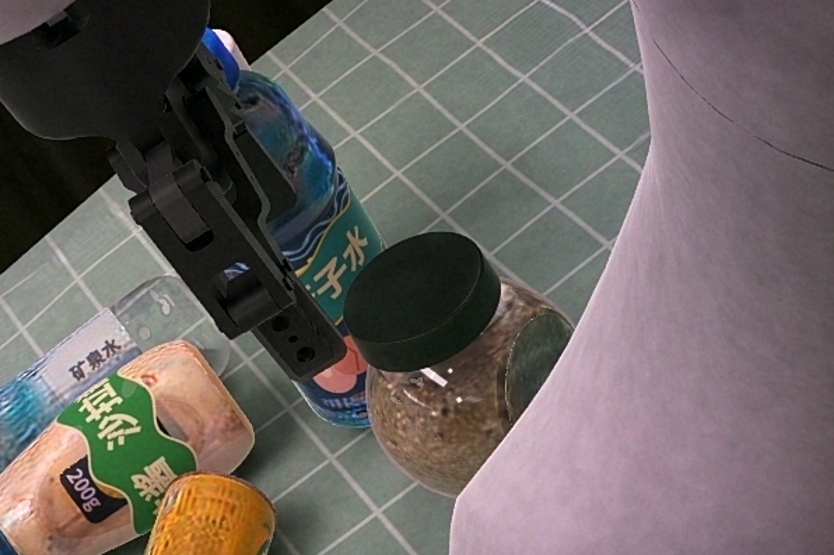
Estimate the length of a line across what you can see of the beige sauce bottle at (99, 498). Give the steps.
Real span ≈ 6.3 cm
Opposite edges: (47, 425), (130, 540)
Span in the image = √((130 − 47)² + (540 − 425)²) = 142 px
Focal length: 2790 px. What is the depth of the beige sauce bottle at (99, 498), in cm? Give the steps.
Depth = focal length × real span ÷ span in the image = 2790 × 6.3 ÷ 142 = 123.8 cm
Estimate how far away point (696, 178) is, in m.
0.464
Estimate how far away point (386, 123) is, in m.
1.379
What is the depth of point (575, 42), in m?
1.356
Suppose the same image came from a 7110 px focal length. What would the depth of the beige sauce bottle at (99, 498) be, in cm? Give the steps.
Depth = focal length × real span ÷ span in the image = 7110 × 6.3 ÷ 142 = 315.4 cm
